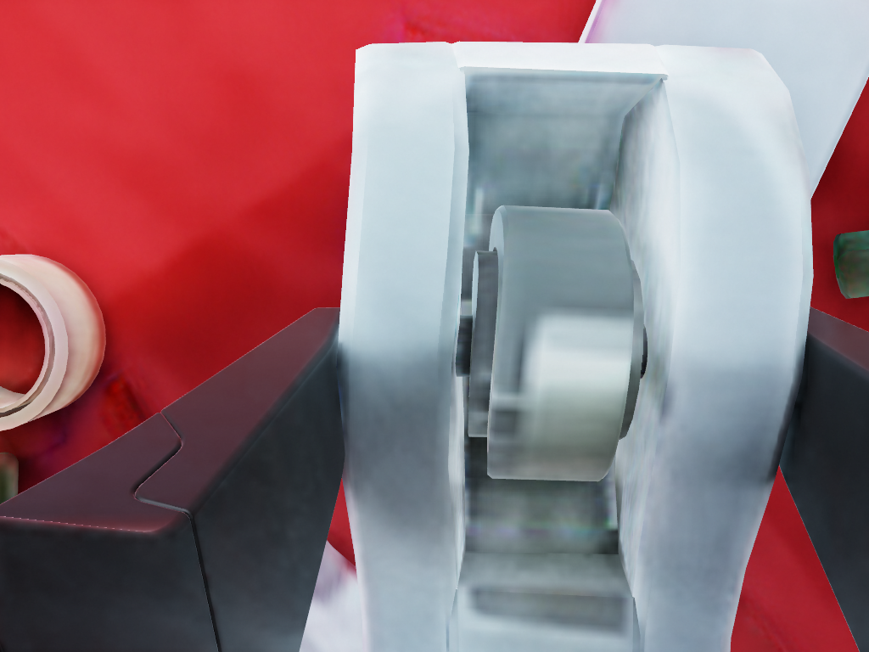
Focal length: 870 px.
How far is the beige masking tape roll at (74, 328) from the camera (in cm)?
19.0
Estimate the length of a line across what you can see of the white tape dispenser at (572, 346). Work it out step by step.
Physical size ≈ 5.1 cm
Edges: (337, 346), (805, 346)
Apparent size = 805 − 337 = 468 px
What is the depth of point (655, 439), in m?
0.10
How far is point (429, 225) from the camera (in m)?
0.09
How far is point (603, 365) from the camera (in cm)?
9.4
